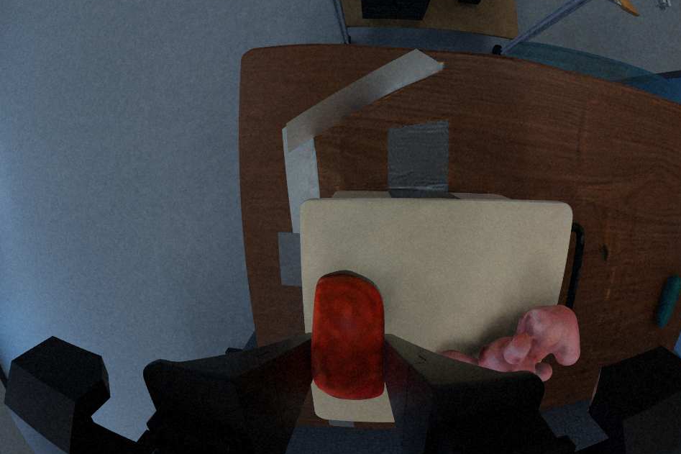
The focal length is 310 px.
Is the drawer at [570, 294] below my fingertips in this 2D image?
no
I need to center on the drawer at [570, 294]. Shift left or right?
right
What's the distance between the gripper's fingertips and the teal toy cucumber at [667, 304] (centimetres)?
41.1 centimetres
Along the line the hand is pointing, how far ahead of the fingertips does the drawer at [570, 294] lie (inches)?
3.6 inches
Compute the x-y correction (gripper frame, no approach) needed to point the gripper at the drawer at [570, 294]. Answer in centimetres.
right 18.2 centimetres; down 2.8 centimetres
